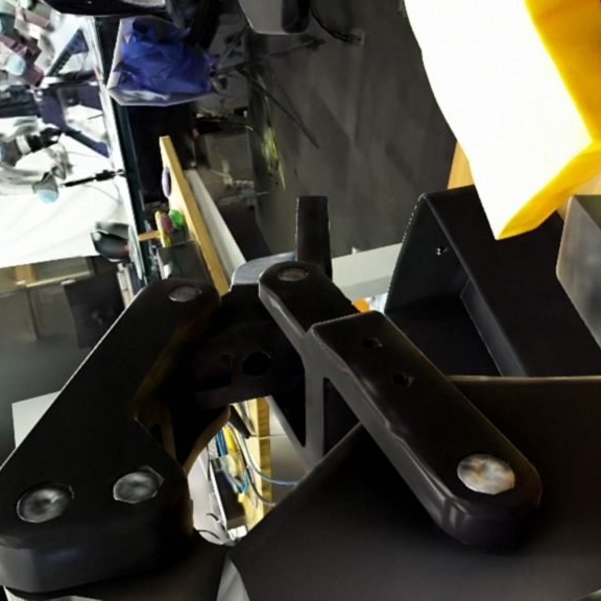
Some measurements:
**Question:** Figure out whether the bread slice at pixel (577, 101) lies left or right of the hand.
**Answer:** Right.

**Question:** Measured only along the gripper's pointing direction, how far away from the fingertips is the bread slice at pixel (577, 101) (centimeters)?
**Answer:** 5.1 cm more.

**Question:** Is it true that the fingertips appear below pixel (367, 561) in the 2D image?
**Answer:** No.

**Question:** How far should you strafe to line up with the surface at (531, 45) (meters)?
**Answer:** 0.036 m to the right, approximately.

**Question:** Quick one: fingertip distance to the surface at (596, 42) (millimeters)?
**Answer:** About 88 mm straight-line.

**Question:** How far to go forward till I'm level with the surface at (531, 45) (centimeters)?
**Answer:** Close to 7.3 cm.

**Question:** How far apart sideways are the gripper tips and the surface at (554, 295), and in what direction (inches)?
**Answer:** About 3.6 in to the right.

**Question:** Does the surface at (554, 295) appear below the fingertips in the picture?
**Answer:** Yes.

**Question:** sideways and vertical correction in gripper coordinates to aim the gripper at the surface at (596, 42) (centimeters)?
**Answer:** It's 5.3 cm to the right and 3.1 cm up in the gripper's frame.

